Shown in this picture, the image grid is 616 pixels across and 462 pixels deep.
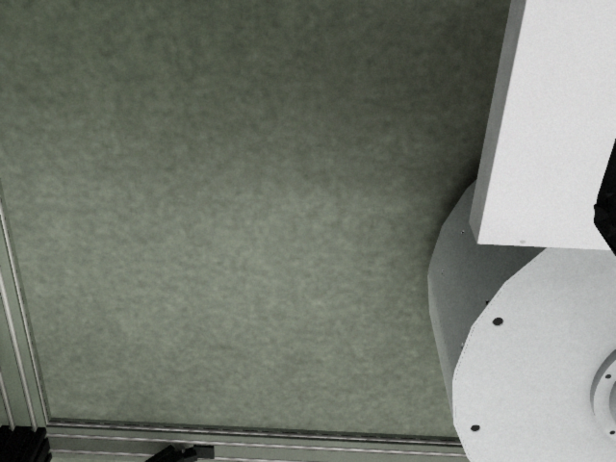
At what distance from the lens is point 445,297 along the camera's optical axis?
2.745 feet

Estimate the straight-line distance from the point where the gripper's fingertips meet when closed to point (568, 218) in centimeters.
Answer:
18.7

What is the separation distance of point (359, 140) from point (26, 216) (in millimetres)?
511

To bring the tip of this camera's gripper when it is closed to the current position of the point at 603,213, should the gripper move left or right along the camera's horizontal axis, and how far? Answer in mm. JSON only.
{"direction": "right", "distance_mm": 47}

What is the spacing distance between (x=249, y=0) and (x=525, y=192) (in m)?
0.663

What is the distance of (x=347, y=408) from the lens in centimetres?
117.8

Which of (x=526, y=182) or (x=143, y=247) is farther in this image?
(x=143, y=247)

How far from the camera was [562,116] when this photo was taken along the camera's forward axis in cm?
23.3

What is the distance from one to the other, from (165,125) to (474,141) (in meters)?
0.428

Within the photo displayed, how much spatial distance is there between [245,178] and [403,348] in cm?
39.8

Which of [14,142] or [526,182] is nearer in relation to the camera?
[526,182]

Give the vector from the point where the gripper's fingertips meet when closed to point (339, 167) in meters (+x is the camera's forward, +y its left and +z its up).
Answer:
(0.846, -0.048, 0.077)

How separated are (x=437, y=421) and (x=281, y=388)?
0.287 m

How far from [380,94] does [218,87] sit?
8.58 inches

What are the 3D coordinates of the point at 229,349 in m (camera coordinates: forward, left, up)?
(1.117, 0.132, -0.200)

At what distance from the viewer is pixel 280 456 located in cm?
121.5

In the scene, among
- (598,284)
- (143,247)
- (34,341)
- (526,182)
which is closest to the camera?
(526,182)

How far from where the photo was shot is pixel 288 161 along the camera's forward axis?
941 millimetres

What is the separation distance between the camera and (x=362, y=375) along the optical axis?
1.138m

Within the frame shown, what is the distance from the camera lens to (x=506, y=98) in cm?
23.1

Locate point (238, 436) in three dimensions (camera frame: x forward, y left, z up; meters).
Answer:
(1.193, 0.125, -0.369)

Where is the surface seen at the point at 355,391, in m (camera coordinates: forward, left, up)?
(1.157, -0.083, -0.279)

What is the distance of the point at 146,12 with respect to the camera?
2.766 feet

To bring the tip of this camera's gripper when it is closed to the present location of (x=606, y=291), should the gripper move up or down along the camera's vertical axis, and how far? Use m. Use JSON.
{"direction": "down", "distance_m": 0.076}

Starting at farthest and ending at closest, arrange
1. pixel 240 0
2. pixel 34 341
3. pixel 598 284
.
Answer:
pixel 34 341, pixel 240 0, pixel 598 284

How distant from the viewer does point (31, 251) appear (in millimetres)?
1029

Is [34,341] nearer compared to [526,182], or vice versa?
[526,182]
